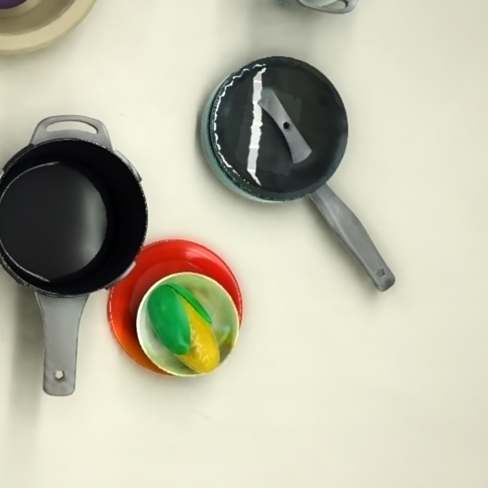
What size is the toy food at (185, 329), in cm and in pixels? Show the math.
Real size ≈ 7.5 cm
Endpoints: (155, 289), (215, 369)
Size in pixels = √((215 - 155)² + (369 - 289)²) = 100 px
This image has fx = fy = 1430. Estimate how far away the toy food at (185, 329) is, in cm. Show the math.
Depth = focal length × real size / size in pixels = 1430 × 7.5 / 100 = 107.2 cm
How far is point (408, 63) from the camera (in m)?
1.172
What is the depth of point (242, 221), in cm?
113.7
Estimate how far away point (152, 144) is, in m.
1.122
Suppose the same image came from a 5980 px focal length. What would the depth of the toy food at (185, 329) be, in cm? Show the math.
Depth = focal length × real size / size in pixels = 5980 × 7.5 / 100 = 448.5 cm
